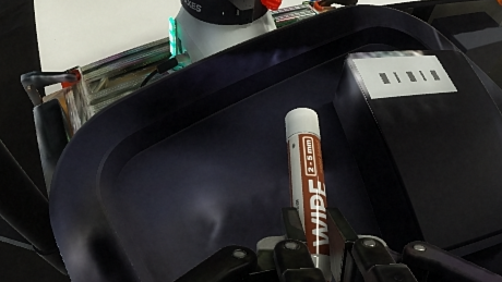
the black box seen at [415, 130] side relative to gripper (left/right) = right
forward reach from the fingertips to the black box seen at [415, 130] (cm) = 5.7
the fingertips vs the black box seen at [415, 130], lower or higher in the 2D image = lower
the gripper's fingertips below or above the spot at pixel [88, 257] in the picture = above
